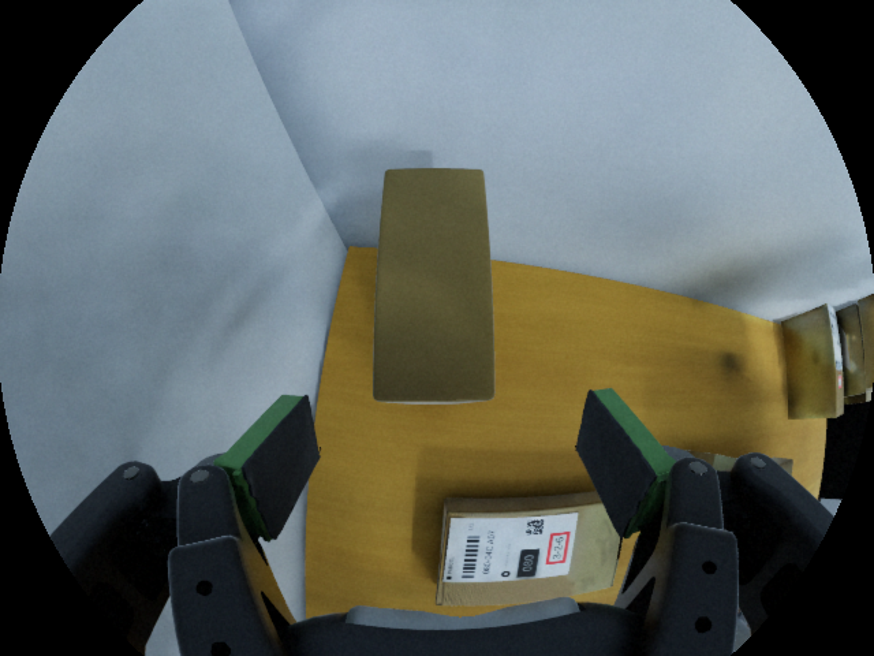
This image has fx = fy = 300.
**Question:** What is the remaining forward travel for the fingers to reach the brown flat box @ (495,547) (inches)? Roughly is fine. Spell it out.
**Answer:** Four inches

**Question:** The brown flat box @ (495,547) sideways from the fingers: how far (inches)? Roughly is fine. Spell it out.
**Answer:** Right two inches

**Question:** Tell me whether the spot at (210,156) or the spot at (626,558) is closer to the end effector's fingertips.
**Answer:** The spot at (210,156)

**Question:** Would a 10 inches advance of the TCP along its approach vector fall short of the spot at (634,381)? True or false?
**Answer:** False

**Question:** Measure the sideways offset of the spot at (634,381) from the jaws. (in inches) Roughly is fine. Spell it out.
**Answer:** Right ten inches

